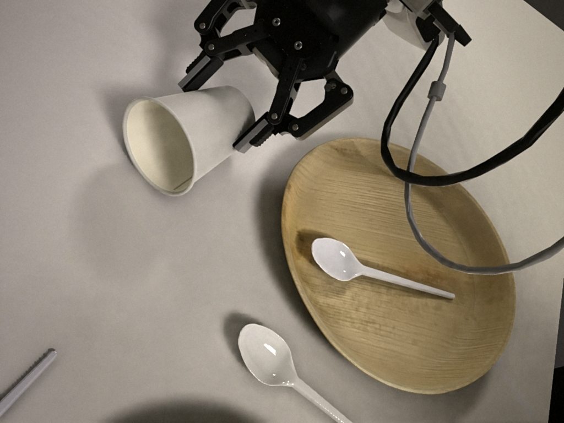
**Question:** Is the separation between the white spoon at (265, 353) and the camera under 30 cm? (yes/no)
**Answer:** No

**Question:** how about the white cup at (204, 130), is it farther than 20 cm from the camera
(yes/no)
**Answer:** Yes

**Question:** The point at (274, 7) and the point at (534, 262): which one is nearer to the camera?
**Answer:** point at (534, 262)

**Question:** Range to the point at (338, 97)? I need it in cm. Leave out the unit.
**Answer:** 39.2

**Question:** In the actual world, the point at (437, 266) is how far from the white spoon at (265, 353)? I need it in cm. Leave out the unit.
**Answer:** 20.8

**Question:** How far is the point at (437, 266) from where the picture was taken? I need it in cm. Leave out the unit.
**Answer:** 49.6

